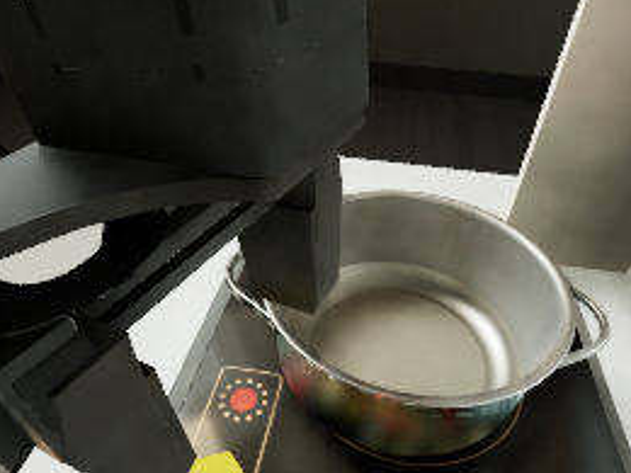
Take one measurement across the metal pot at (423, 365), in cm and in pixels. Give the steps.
Physical size: about 12.2 cm
Edge pixels: (290, 388), (531, 239)
Size in pixels = sqrt((531 - 290)^2 + (388 - 239)^2) = 283 px
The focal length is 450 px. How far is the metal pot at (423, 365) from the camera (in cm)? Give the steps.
Depth = focal length * physical size / size in pixels = 450 * 12.2 / 283 = 19.4 cm
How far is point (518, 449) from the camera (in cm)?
18.1
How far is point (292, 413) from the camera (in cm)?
19.0
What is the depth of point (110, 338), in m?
0.062
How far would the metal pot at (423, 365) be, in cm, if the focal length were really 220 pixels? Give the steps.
Depth = focal length * physical size / size in pixels = 220 * 12.2 / 283 = 9.5 cm
